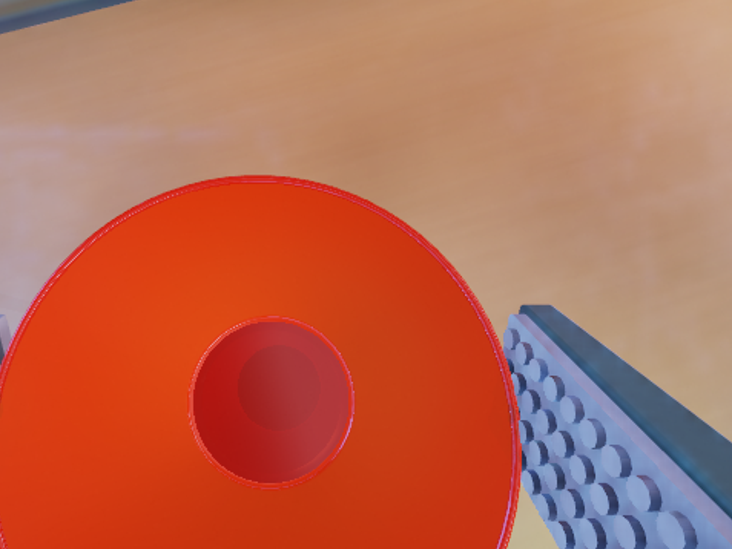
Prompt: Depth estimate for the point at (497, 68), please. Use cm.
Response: 36.6

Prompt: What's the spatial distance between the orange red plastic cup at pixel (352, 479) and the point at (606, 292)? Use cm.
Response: 26.9

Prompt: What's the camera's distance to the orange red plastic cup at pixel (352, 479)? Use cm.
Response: 12.5

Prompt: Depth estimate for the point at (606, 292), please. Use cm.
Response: 34.1

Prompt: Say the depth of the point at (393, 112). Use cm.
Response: 34.5

